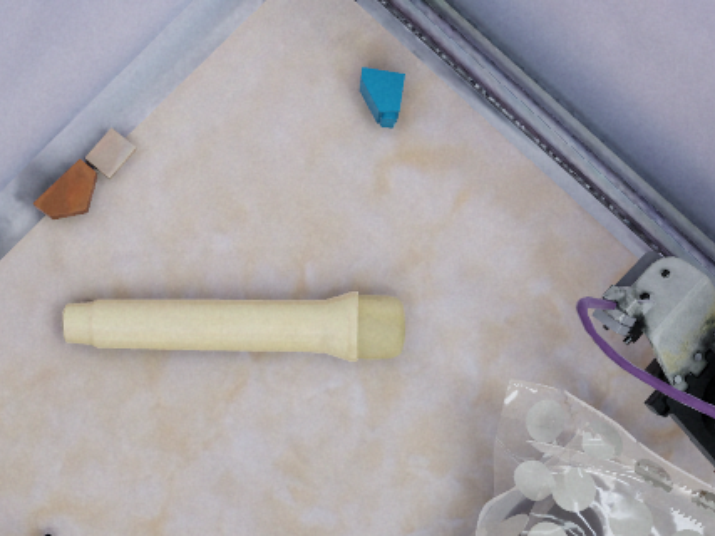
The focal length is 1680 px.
Can you tell how far the pale yellow microphone near <272, 324> is from the camera (feet)? No need to be exact. -> I'd estimate 4 feet.
Can you tell how far the spot at pixel <712, 436> is from the camera (feet)? No need to be exact. -> I'd estimate 4 feet.
Can you tell how far the brown wooden block near <62, 193> is from the camera (feet)? No need to be exact. -> I'd estimate 4 feet.
Can you tell how far the tan wooden block near <109, 148> is from the camera (feet)? No need to be exact. -> I'd estimate 4 feet.
Can you tell how far the blue block near <375, 84> is from the camera (feet)? No need to be exact. -> I'd estimate 4 feet.
Can you tell how far the spot at pixel <392, 10> is from the camera (feet)? No need to be exact. -> I'd estimate 4 feet.
